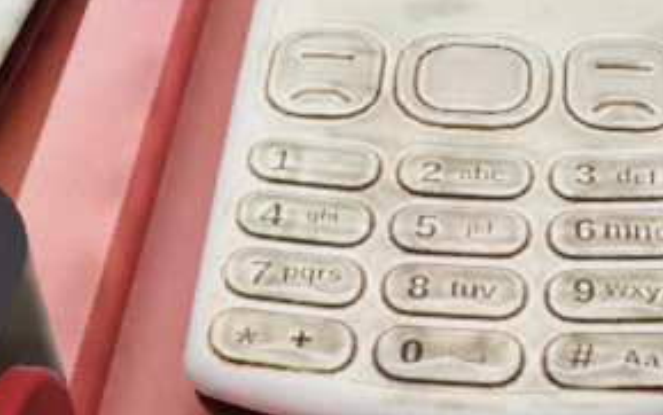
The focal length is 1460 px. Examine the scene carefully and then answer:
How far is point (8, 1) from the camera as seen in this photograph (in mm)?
182

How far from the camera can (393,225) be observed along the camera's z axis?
0.494ft

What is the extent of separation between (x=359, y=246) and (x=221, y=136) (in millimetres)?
39

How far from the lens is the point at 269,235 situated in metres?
0.151

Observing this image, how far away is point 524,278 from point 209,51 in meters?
0.065

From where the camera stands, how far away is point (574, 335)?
0.457 feet

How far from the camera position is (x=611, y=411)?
0.135 meters

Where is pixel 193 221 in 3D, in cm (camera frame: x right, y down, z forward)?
(-1.6, 0.2, 17.2)

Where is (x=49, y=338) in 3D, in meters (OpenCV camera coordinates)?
(-0.021, 0.010, 0.106)

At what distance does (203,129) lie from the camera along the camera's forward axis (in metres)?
0.183

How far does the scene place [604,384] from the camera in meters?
0.135

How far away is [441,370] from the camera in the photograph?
0.137 meters

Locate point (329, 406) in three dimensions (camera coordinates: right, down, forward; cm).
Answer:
(0.0, 1.9, 13.7)

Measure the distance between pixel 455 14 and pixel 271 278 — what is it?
46 millimetres

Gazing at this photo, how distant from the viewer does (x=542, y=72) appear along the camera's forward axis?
6.50 inches
